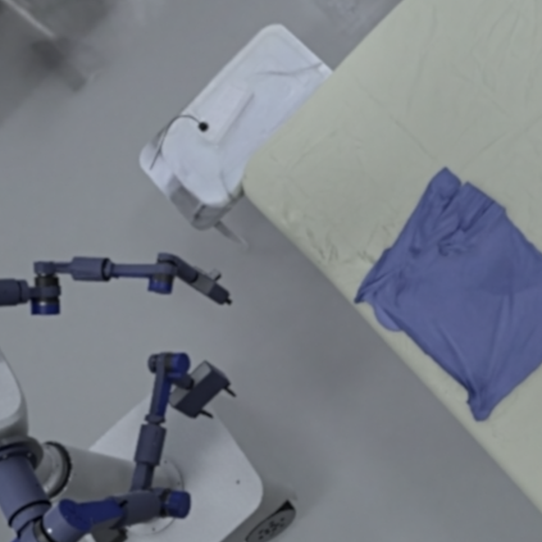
### Camera distance of the surface at (210, 397)? In feet, please.
7.8

### Could you estimate how far the surface at (523, 262) is from the camera? In feet, please.
7.6

### What depth does the camera see the surface at (177, 525) at? In feet, please.
8.7

### I'd like the distance from the camera to the blue shirt at pixel (481, 292). In feet, please.
7.7

### Work out how far the surface at (22, 295) is from the camera's viewpoint. In feet, please.
7.7

